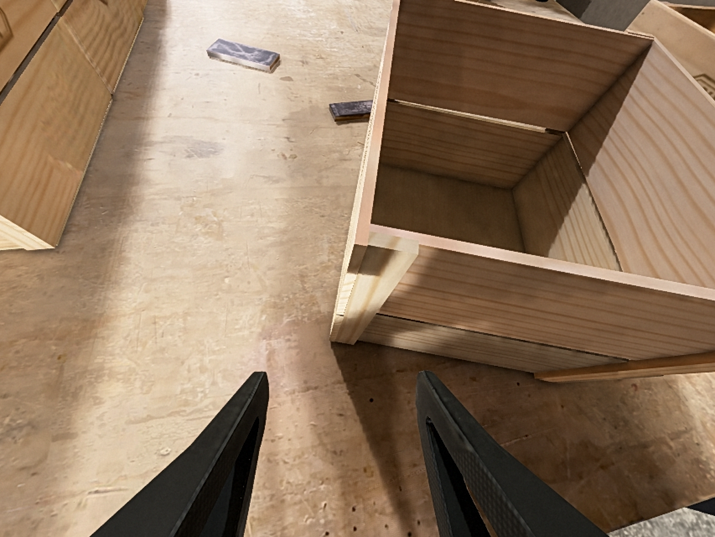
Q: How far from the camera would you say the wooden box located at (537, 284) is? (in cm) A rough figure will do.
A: 14cm
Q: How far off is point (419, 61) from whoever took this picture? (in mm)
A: 337mm
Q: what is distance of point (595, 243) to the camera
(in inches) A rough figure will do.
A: 13in
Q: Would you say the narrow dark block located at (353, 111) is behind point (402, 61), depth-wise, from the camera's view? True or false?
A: true
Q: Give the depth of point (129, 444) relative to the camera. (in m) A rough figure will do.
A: 0.24m
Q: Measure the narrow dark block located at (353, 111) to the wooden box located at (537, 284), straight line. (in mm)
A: 527mm
